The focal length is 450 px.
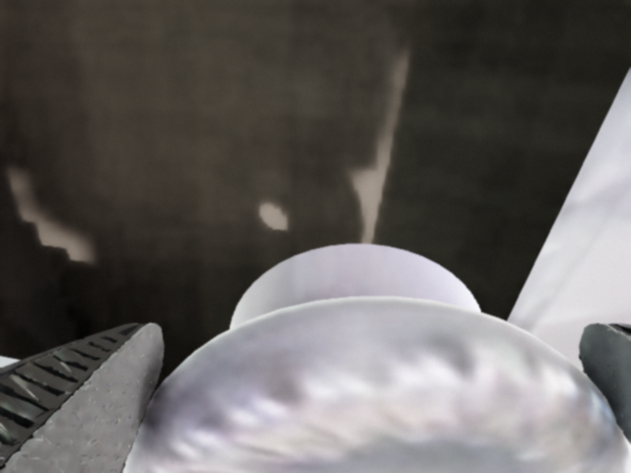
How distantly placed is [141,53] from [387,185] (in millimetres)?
136

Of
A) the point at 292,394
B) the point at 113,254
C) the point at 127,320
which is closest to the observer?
the point at 292,394

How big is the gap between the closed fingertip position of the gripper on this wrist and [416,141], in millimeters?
140

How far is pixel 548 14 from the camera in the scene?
7.73 inches

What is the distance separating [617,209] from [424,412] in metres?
0.094

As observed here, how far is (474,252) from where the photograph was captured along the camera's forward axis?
266 mm

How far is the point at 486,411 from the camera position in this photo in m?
0.073

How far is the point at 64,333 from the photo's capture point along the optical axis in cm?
30.3

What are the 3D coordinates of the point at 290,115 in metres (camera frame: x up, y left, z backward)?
(0.060, 0.012, -0.221)

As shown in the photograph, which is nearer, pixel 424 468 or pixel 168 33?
pixel 424 468

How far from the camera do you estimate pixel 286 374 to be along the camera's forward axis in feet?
0.235

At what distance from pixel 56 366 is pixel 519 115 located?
22.1 cm

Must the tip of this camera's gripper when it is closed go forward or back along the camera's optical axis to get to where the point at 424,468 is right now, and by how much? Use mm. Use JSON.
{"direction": "back", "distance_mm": 28}

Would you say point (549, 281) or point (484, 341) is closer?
point (484, 341)

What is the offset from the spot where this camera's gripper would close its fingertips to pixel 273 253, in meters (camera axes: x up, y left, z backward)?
(0.005, 0.037, -0.157)

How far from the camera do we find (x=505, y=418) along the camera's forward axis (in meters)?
0.074

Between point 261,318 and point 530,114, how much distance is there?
0.195m

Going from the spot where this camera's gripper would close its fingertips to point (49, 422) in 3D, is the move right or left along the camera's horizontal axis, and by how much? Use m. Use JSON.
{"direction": "left", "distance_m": 0.046}

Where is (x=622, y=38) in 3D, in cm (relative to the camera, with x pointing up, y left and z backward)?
(8.9, -13.8, -20.2)

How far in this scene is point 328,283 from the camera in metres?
0.112

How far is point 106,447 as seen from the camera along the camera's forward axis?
0.236 feet

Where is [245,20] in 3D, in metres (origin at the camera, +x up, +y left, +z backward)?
(0.095, 0.031, -0.198)

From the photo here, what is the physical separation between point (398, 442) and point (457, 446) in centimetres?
1.0

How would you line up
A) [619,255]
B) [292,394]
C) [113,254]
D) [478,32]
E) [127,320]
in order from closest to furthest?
[292,394], [619,255], [478,32], [113,254], [127,320]

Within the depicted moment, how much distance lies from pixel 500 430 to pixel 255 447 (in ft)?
0.136

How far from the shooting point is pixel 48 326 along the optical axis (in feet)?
0.983

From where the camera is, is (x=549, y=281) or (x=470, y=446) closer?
(x=470, y=446)
